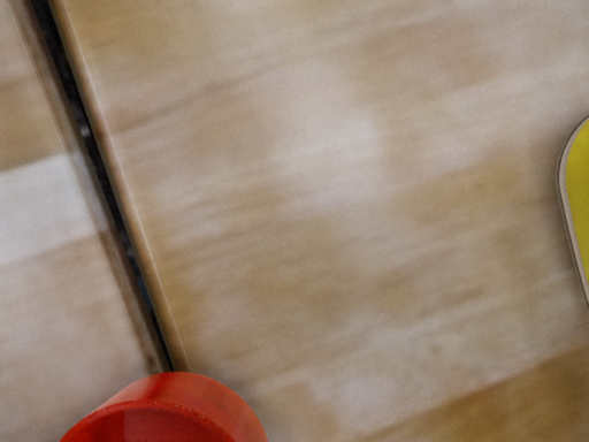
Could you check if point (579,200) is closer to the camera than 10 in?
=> yes
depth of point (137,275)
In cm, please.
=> 113.6 cm, roughly.
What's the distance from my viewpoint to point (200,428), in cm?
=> Approximately 18.6 cm.
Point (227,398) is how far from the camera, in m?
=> 0.176 m.
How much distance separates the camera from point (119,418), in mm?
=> Roughly 188 mm.
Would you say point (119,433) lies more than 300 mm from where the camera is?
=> no
